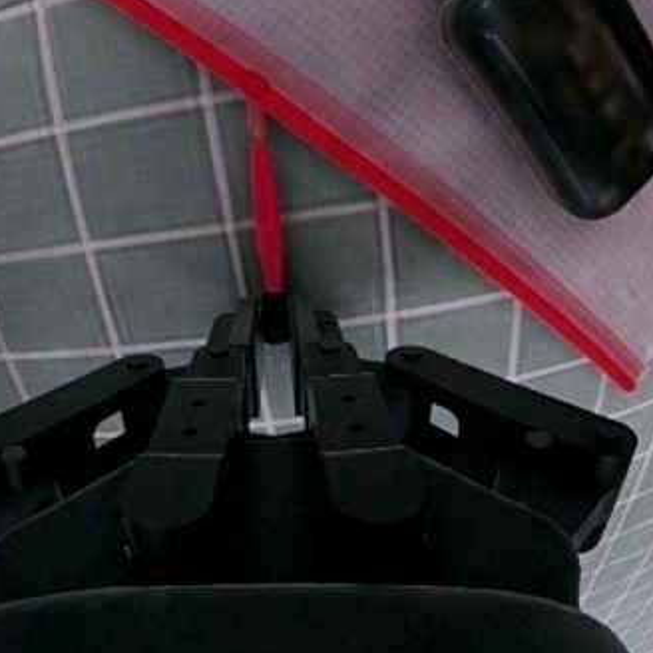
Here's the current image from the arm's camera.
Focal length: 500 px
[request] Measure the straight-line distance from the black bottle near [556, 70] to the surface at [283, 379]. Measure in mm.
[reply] 131 millimetres or so.
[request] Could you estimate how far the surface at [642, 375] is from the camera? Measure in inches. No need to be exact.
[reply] It's about 8 inches away.
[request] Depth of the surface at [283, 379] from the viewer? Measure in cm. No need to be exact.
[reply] I'd estimate 18 centimetres.
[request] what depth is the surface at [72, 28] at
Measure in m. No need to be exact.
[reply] Roughly 0.11 metres.
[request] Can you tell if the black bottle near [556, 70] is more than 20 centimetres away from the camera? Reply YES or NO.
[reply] NO
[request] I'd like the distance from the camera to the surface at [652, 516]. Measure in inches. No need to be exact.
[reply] Estimated at 11 inches.
